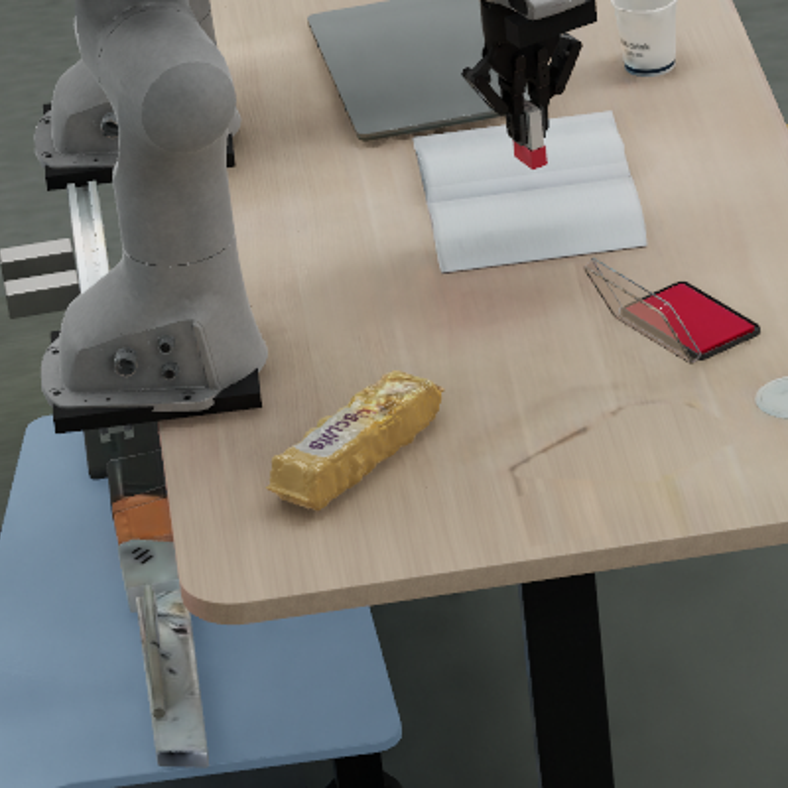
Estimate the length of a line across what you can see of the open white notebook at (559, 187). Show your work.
Physical size ≈ 21.5 cm
Edge pixels: (427, 206), (632, 178)
Size in the image = √((632 − 427)² + (206 − 178)²) = 207 px
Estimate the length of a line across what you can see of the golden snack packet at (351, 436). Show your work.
Physical size ≈ 6.4 cm
Edge pixels: (334, 413), (375, 466)
Size in the image = √((375 − 334)² + (466 − 413)²) = 67 px
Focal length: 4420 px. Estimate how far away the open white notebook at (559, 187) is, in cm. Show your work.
Depth = focal length × physical size ÷ size in the image = 4420 × 21.5 ÷ 207 = 459.1 cm
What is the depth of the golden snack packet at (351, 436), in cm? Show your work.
Depth = focal length × physical size ÷ size in the image = 4420 × 6.4 ÷ 67 = 422.2 cm
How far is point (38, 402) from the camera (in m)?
5.722
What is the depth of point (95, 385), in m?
4.309
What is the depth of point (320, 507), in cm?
412.6
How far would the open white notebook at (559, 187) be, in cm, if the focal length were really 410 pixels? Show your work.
Depth = focal length × physical size ÷ size in the image = 410 × 21.5 ÷ 207 = 42.6 cm
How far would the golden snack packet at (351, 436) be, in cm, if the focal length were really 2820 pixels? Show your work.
Depth = focal length × physical size ÷ size in the image = 2820 × 6.4 ÷ 67 = 269.4 cm
